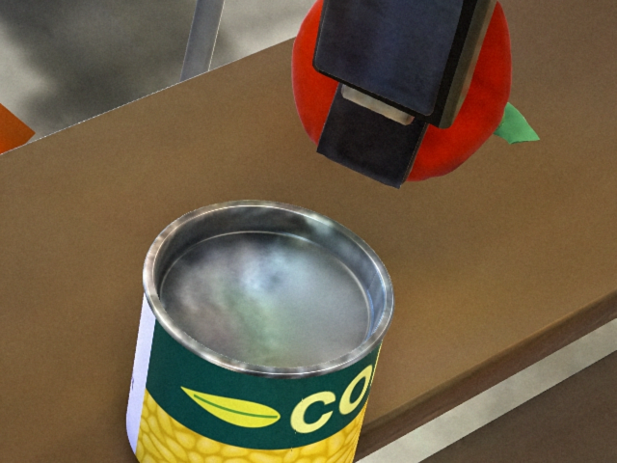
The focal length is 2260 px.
| the surface at 79,398 depth (from camera) | 623 mm |
| distance from the corn can @ 269,313 to the surface at 539,267 | 132 mm |
| closer to camera (the surface at 477,247 vs the corn can @ 269,313) | the corn can @ 269,313 |
| depth of the surface at 496,286 | 684 mm |
| distance from camera to the surface at 539,267 | 694 mm |
| direct distance the surface at 496,286–the surface at 371,355 | 111 mm |
| the surface at 59,82 depth value | 2058 mm |
